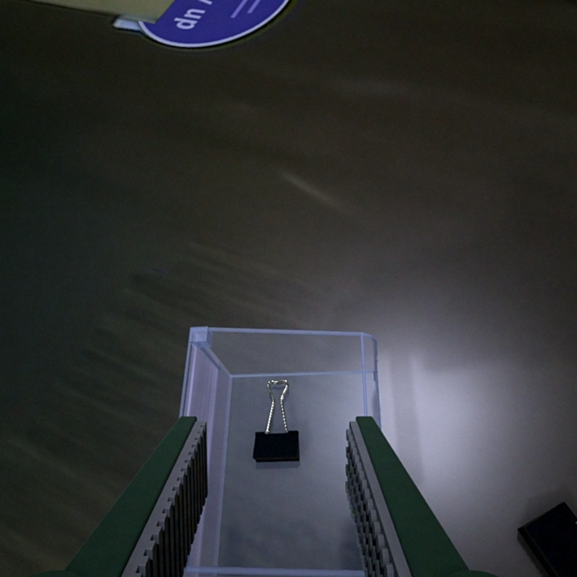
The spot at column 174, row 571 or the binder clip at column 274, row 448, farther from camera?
The binder clip at column 274, row 448
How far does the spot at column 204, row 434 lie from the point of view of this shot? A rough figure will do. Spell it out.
Fourteen centimetres
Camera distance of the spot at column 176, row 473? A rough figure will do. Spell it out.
Eleven centimetres
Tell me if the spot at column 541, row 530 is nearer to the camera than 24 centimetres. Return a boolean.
True
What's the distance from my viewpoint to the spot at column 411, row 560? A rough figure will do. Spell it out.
Eight centimetres
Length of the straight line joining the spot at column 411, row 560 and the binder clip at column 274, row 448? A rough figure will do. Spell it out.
Fourteen centimetres
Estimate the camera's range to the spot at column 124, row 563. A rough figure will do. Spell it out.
Eight centimetres
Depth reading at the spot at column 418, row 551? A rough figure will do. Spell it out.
Eight centimetres
